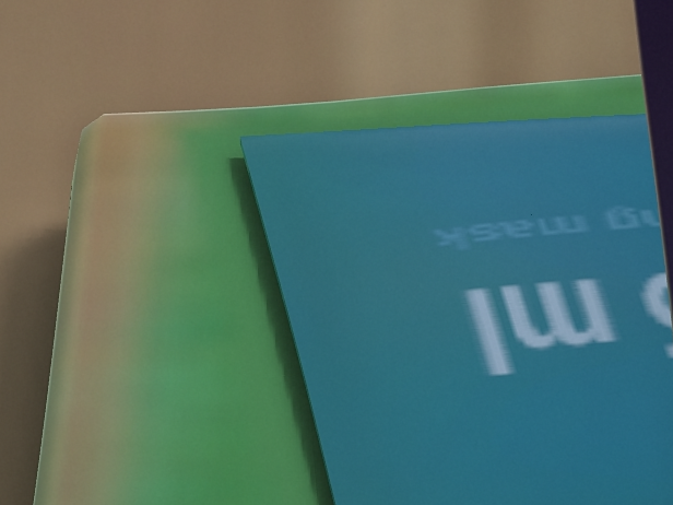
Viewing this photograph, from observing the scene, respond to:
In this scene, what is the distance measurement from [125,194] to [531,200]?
62mm

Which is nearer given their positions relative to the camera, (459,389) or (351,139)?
(459,389)

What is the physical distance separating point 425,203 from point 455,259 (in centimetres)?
1.4

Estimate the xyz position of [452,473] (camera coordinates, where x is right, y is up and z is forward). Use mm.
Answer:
(16, -30, 570)

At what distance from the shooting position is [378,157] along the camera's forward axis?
62.7cm

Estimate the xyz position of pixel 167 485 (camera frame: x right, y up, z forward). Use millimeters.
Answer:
(-23, -32, 575)

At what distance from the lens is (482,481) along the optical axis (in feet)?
1.867

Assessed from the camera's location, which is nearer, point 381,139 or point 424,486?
point 424,486

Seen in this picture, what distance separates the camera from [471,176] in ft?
2.036

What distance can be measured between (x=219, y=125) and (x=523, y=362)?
3.07 inches

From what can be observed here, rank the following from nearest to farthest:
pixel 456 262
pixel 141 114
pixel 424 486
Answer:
pixel 424 486
pixel 456 262
pixel 141 114

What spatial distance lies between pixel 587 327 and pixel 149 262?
0.221ft

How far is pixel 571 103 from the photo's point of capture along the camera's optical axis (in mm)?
642

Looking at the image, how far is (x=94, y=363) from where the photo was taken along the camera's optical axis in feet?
1.957

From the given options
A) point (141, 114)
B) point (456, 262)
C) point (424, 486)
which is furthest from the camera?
point (141, 114)

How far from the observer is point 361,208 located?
61.7 centimetres

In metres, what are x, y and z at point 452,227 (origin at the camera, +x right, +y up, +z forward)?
(0.017, 0.004, 0.611)

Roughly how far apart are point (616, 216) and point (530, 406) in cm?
4.2

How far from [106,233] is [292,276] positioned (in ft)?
0.105

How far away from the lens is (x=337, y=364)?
589mm

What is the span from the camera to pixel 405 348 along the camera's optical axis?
59.2 cm

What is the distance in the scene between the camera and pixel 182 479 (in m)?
0.576
